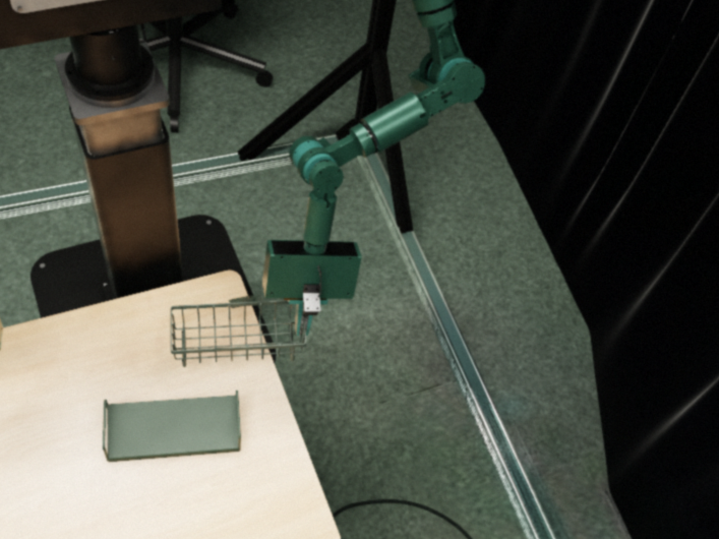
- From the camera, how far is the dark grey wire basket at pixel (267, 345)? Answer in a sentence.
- Seen from the camera, the dark grey wire basket at pixel (267, 345) lies at a depth of 4.6ft.
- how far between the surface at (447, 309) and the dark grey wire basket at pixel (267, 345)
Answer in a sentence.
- distance from the surface at (447, 309) to the dark grey wire basket at pixel (267, 345) is roughly 3.5ft
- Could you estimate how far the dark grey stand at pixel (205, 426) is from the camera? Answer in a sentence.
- The picture puts the dark grey stand at pixel (205, 426) at a depth of 4.8ft.
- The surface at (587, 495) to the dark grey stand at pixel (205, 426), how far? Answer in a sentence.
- The distance of the surface at (587, 495) from the dark grey stand at pixel (205, 426) is about 3.8ft.
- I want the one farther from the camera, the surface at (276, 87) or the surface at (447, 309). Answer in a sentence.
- Of the surface at (276, 87) and the surface at (447, 309), the one farther from the camera is the surface at (276, 87).
